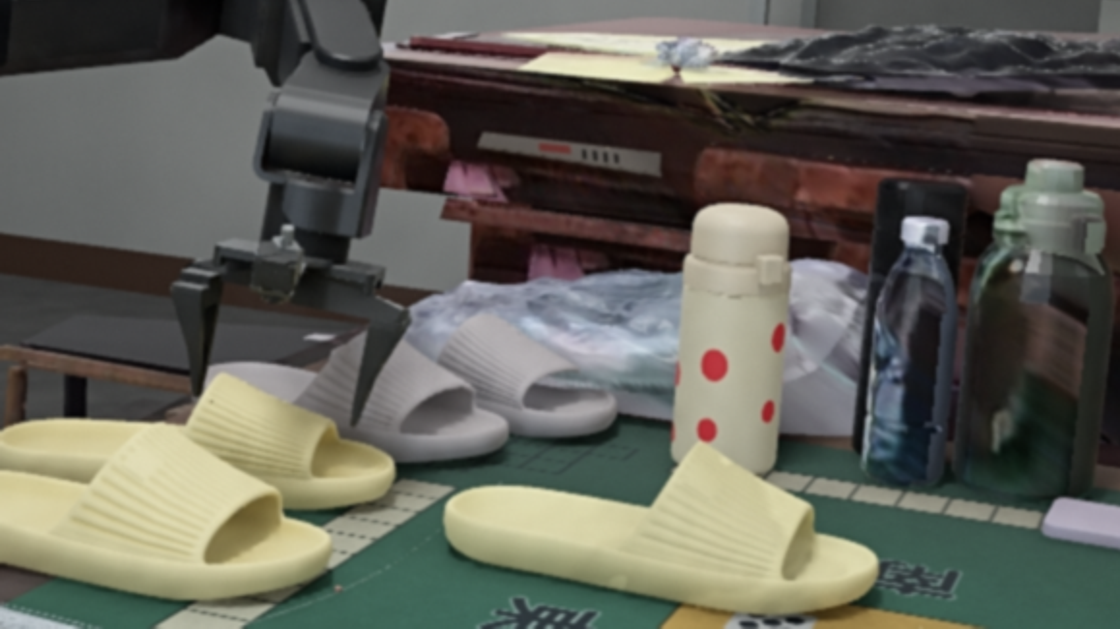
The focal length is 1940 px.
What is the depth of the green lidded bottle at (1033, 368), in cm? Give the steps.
Real size ≈ 21.3 cm
Edge pixels: (1019, 500), (1054, 191)
Size in the image = √((1054 − 1019)² + (500 − 191)²) = 311 px
Distance from the camera = focal length × real size / size in the image = 1940 × 21.3 / 311 = 132.9 cm
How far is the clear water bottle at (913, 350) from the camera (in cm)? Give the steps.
Real size ≈ 16.9 cm
Edge pixels: (901, 485), (923, 244)
Size in the image = √((923 − 901)² + (485 − 244)²) = 242 px
Distance from the camera = focal length × real size / size in the image = 1940 × 16.9 / 242 = 135.5 cm
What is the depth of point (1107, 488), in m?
1.394
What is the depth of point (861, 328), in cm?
145.1
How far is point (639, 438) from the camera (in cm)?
143.9
